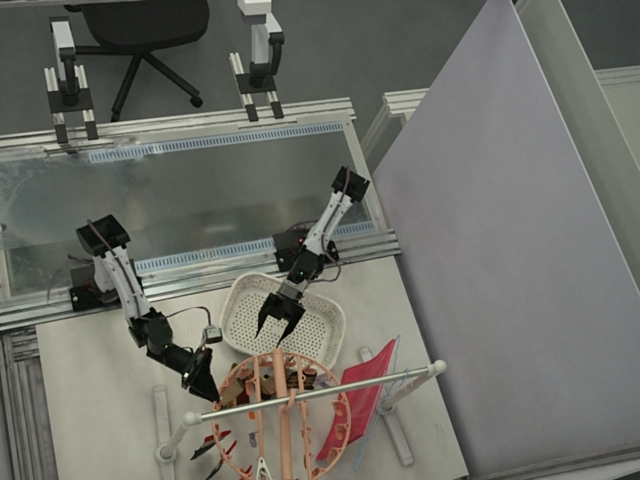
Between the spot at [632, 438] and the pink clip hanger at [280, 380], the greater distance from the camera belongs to the pink clip hanger at [280, 380].
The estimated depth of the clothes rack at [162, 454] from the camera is 1.9 meters.
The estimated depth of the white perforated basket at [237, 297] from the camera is 2.2 meters.
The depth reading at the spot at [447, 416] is 2.2 meters.
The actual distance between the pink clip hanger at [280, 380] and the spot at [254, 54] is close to 1.2 meters.
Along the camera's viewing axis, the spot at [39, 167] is 2.2 meters out.
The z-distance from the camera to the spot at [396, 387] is 2.2 meters.
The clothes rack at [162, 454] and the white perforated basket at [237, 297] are 0.5 meters apart.
